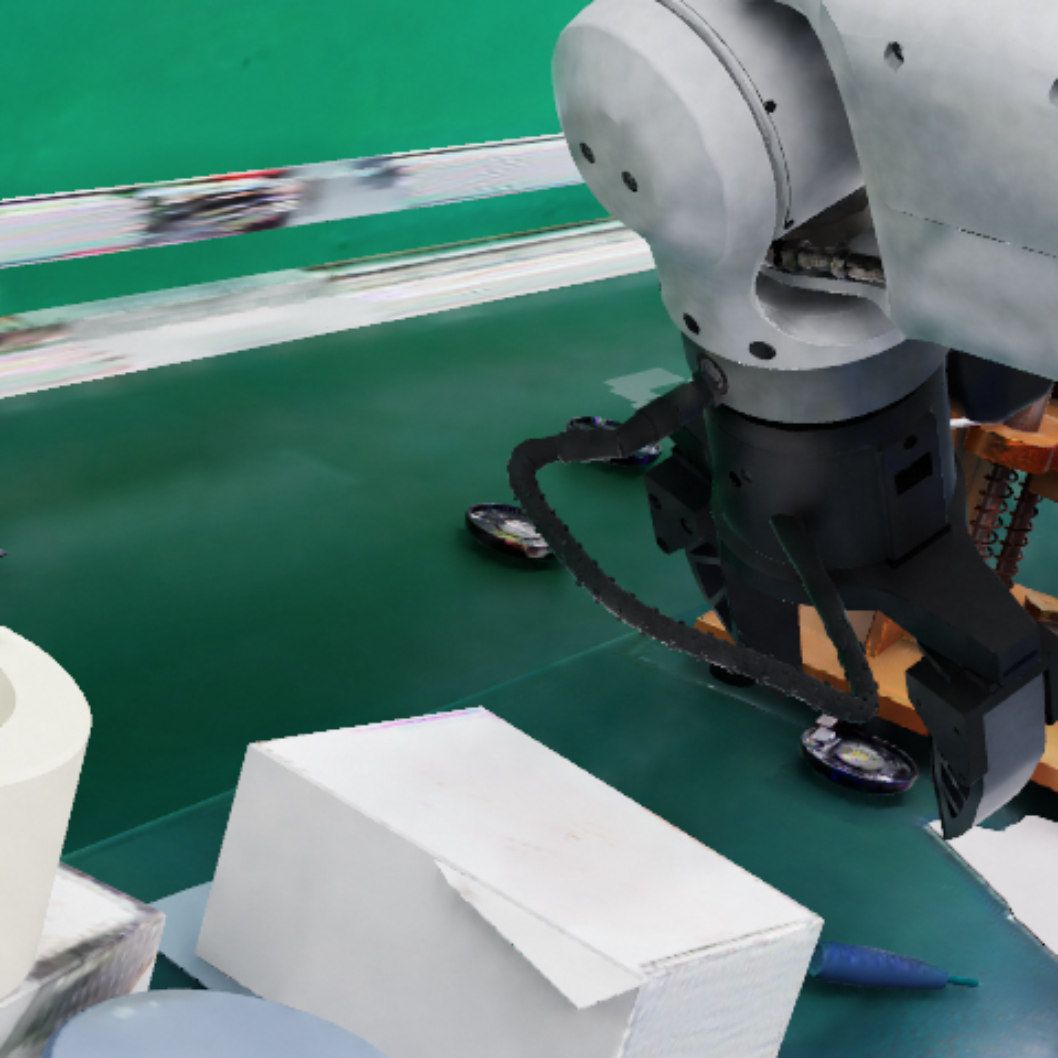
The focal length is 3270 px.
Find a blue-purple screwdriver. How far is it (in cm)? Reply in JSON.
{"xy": [823, 962], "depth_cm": 97.9}
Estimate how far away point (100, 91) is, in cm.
136.1
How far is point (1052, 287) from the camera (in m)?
0.737
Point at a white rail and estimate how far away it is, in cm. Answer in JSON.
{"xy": [153, 223], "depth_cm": 132.9}
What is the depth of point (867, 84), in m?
0.744
